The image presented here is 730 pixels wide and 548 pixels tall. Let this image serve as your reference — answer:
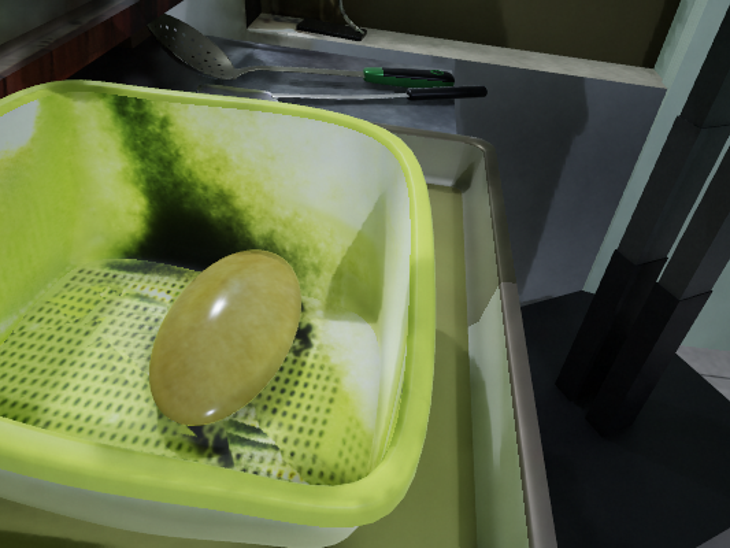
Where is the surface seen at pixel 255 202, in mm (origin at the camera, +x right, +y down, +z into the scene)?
(-76, -50, 409)

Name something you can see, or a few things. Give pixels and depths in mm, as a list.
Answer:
- green handled metal strainer (407,74): 737 mm
- steel spatula (445,92): 719 mm

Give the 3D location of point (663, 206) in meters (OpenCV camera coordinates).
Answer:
(0.465, -0.106, 0.890)

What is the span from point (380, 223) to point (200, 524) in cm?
21.7

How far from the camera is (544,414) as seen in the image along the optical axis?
3.749 ft

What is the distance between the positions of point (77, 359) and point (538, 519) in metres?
0.264

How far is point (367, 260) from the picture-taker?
403 mm

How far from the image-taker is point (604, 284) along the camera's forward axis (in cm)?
102.9

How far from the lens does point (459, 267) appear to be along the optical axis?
0.454 metres

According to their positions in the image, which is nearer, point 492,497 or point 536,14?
point 492,497

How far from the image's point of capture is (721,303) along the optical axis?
1.608 metres

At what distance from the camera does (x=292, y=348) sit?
1.198 feet

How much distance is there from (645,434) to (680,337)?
0.829ft

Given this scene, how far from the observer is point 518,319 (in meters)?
0.346

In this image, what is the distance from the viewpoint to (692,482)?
104.8 centimetres

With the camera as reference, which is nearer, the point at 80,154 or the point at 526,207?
the point at 80,154

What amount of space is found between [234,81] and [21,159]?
0.391 meters

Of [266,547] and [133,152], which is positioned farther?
[133,152]
